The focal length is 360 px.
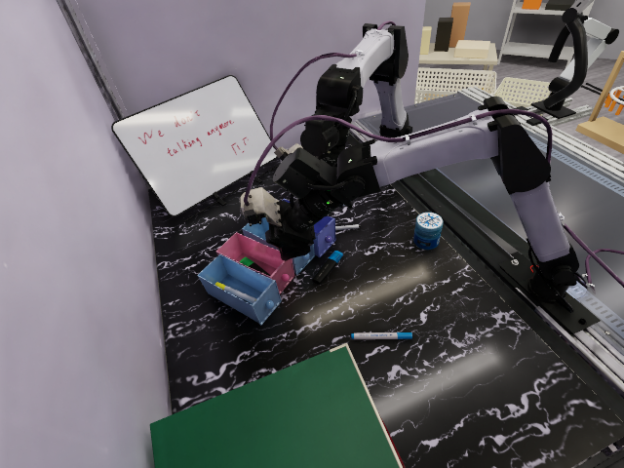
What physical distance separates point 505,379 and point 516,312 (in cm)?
16.5

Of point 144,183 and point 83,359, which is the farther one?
point 144,183

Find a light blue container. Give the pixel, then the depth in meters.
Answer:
[233, 278], 0.886 meters

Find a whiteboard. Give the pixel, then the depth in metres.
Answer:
(207, 140), 1.107 metres

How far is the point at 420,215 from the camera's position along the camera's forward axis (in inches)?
34.91

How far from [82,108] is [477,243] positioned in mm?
968

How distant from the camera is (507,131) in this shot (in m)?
0.49

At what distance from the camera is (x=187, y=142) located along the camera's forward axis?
3.531 feet

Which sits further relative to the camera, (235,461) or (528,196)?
(528,196)

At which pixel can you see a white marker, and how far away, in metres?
(368,335), 0.733 metres

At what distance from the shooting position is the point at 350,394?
21.68 inches

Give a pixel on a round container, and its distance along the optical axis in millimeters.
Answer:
(421, 244), 893 millimeters

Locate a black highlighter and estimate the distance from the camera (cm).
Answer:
(329, 264), 87.4 cm

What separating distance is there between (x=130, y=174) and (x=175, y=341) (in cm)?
55.9

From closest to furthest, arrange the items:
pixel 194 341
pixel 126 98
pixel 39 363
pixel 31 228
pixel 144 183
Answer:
pixel 39 363, pixel 31 228, pixel 194 341, pixel 126 98, pixel 144 183

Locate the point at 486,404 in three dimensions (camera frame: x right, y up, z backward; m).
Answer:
(0.305, -0.298, -0.632)

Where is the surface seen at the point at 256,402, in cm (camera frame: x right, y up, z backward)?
(-8.3, -25.3, -54.3)

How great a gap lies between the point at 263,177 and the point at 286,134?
257 millimetres

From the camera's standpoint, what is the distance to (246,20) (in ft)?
3.56

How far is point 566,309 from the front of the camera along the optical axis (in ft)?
2.39

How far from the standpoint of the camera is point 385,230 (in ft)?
3.16

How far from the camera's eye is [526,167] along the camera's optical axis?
52.4 centimetres
